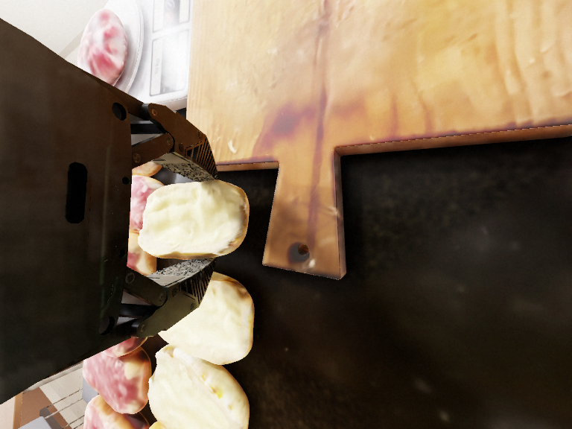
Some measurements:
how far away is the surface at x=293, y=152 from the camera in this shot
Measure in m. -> 0.157m
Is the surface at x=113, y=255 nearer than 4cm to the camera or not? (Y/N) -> N
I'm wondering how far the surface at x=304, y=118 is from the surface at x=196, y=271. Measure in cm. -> 13.5cm
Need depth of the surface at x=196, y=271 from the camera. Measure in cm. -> 14.7cm
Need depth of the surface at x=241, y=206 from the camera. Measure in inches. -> 6.6in
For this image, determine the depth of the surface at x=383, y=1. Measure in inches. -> 5.2in
